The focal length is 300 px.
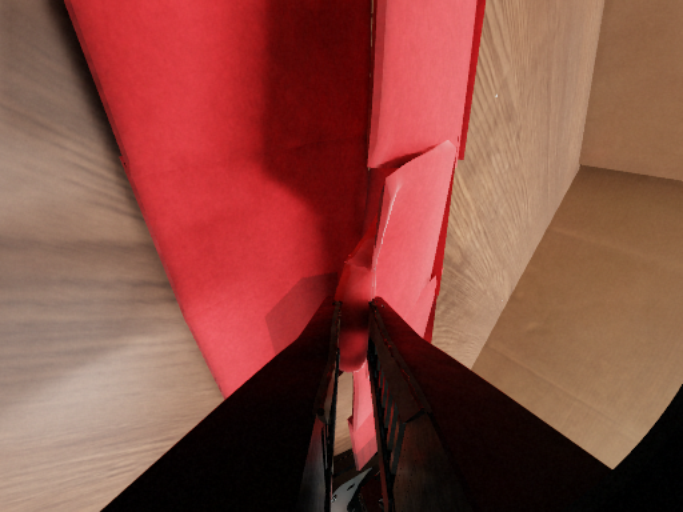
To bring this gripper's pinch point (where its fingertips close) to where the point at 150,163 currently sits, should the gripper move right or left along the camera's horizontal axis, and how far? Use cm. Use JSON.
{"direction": "left", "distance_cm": 7.5}

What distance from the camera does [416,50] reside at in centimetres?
9.2

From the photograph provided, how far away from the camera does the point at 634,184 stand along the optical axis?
2.507 ft

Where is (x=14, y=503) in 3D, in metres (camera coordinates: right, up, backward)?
(-0.148, -0.112, -0.134)

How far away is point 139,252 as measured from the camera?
13.1 cm

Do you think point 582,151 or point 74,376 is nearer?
point 74,376

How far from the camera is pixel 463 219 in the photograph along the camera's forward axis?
38.1 cm

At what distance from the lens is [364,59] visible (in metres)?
0.160

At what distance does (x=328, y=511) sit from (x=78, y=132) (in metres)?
0.140

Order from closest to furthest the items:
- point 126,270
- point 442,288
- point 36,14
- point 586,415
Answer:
point 36,14
point 126,270
point 442,288
point 586,415

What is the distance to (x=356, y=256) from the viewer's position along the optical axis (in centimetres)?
9.8

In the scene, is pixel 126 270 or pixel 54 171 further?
pixel 126 270

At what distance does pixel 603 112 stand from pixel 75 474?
36.18 inches

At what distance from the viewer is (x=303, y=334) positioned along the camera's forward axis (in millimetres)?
71

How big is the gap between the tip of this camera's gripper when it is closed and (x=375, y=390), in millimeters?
27

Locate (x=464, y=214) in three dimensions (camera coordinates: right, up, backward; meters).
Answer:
(0.156, 0.053, -0.377)

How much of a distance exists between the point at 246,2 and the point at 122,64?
0.051m

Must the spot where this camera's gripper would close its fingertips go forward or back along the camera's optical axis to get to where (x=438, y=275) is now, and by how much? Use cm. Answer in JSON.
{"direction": "forward", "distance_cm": 6.5}

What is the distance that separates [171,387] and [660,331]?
0.960 metres

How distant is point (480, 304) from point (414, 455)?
25.55 inches

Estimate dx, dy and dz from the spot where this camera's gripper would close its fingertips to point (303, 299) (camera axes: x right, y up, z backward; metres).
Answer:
(-0.031, -0.011, -0.107)

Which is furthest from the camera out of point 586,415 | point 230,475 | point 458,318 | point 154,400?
point 586,415

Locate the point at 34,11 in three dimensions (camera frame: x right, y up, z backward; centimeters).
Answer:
(-9.0, 7.1, -8.7)

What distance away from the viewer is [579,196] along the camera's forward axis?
2.700ft

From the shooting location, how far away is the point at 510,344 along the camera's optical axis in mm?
820

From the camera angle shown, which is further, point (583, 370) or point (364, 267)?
point (583, 370)

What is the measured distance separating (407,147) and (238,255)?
0.103m
